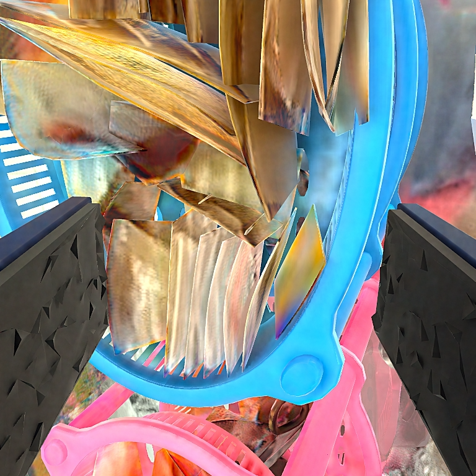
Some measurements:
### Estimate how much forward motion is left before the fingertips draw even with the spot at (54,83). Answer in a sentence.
Along the tool axis, the spot at (54,83) sits beyond the tool tip by 12.8 cm.

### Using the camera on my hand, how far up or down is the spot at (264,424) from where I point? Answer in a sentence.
To line the gripper up with the spot at (264,424) in its own frame, it must move 25.3 cm down.

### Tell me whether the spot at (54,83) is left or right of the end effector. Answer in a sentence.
To bring the tool in line with the spot at (54,83), nudge it left.

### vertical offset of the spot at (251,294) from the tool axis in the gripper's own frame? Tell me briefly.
The gripper should go 6.5 cm down.

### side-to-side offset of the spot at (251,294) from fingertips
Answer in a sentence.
Laterally, the spot at (251,294) lies away from the gripper tips by 0.5 cm to the right.

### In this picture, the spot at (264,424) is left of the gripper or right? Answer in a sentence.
The lateral correction needed for the spot at (264,424) is to the right.

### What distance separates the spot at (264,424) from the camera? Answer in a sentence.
The distance from the camera to the spot at (264,424) is 41.6 cm.

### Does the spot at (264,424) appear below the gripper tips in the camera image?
Yes.

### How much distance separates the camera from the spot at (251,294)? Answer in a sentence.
The estimated depth of the spot at (251,294) from the camera is 23.2 cm.

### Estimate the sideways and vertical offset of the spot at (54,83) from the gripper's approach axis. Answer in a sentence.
It's 8.1 cm to the left and 3.4 cm up in the gripper's frame.

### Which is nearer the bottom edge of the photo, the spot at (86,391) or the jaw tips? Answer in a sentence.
The spot at (86,391) is closer to the bottom edge than the jaw tips.

